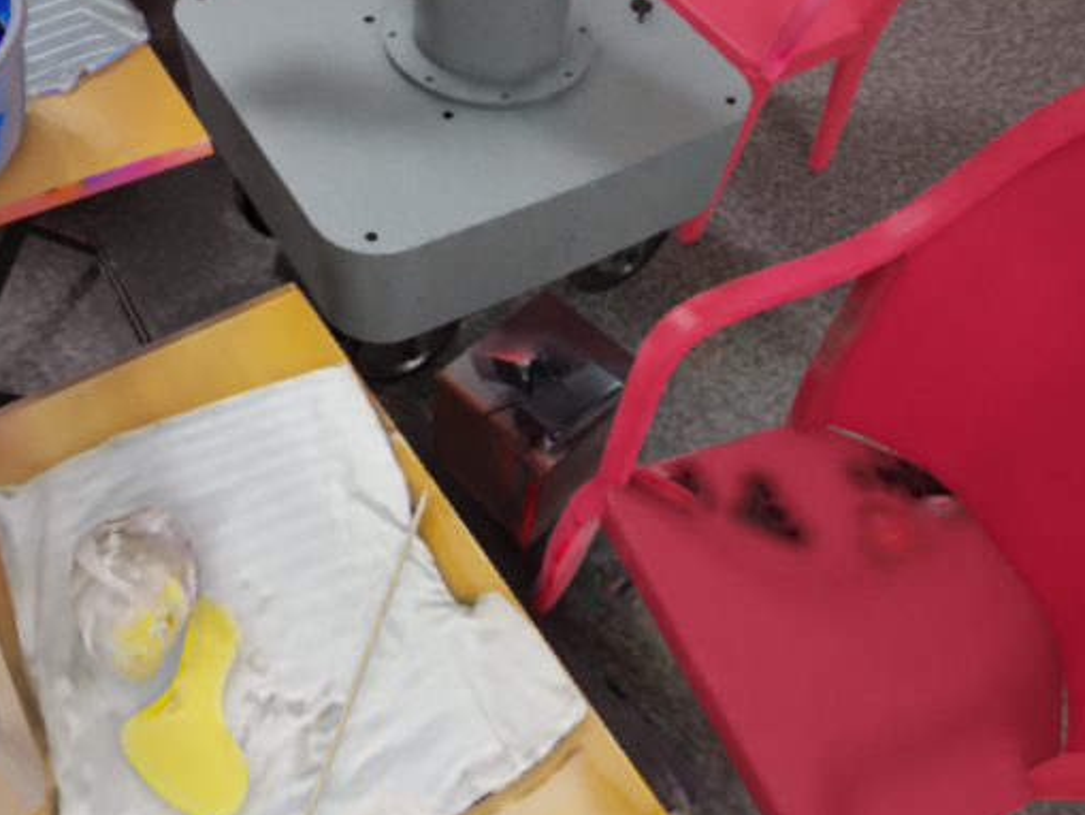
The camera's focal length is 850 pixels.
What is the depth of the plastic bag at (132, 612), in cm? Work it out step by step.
True size ≈ 10.6 cm
Edges: (132, 509), (132, 680)
Size in the image = 680 - 509 = 171 px
Depth = focal length · true size / size in the image = 850 · 10.6 / 171 = 52.7 cm
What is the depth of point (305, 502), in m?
0.56
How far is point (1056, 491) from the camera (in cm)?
73.9
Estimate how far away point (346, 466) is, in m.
0.58
